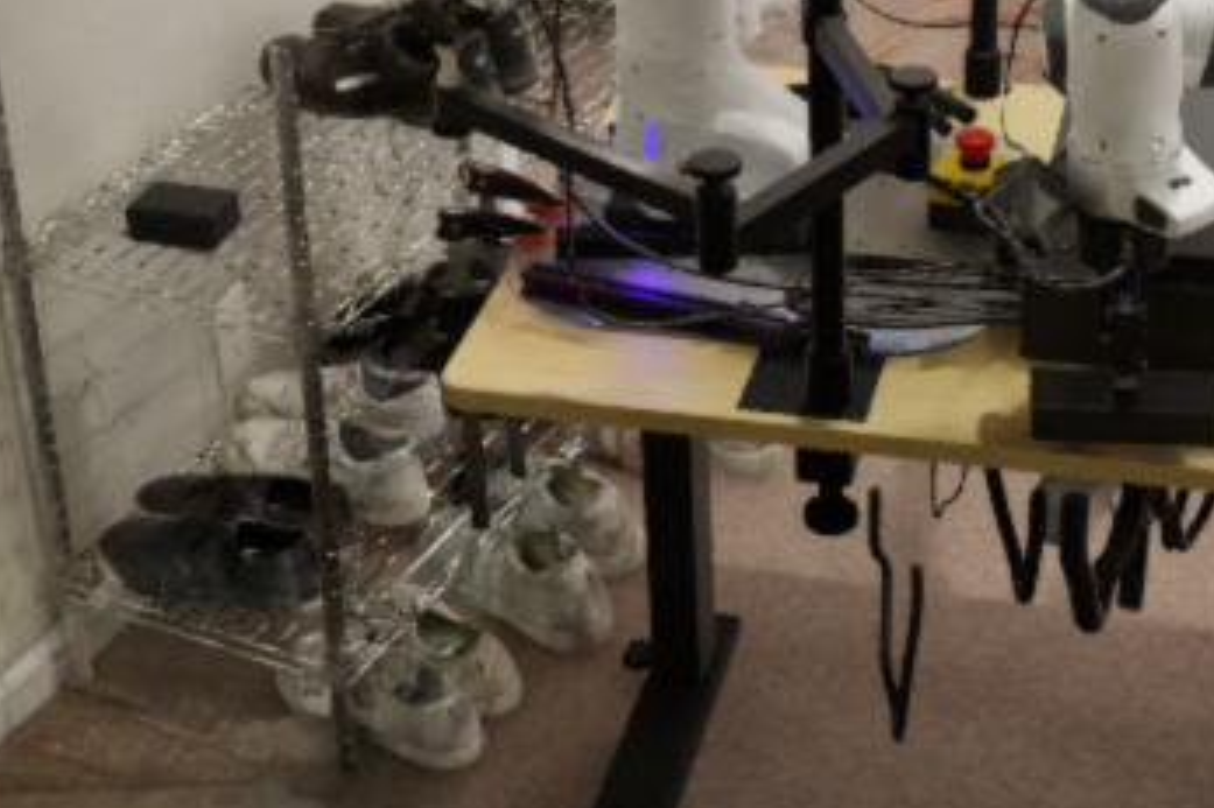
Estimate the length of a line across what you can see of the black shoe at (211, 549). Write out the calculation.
Physical size ≈ 9.5 cm
Edge pixels: (205, 601), (216, 517)
Apparent size = sqrt((216 - 205)^2 + (601 - 517)^2) = 85 px
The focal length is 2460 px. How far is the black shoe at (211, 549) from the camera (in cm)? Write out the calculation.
Distance = focal length * physical size / apparent size = 2460 * 9.5 / 85 = 274.9 cm
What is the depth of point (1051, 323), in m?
2.082
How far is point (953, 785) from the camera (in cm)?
270.5
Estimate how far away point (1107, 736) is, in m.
2.772
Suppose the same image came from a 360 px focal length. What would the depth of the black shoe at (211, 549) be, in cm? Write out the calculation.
Distance = focal length * physical size / apparent size = 360 * 9.5 / 85 = 40.2 cm
